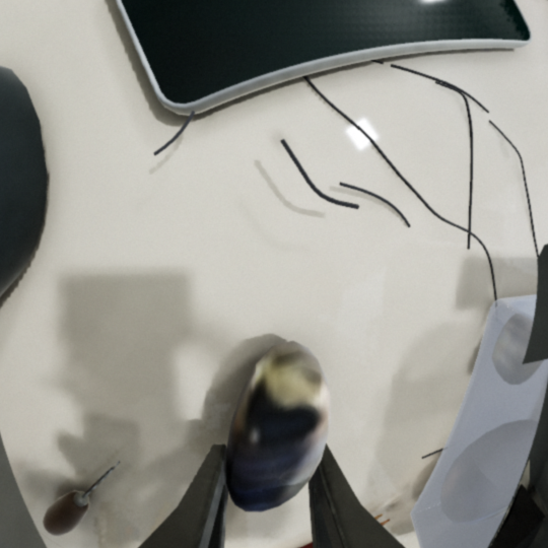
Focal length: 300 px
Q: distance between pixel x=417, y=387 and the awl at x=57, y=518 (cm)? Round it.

23 cm

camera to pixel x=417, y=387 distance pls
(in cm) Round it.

12 cm

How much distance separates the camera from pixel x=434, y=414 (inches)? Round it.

5 in

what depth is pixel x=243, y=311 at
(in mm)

102 mm

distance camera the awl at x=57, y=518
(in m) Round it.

0.11 m

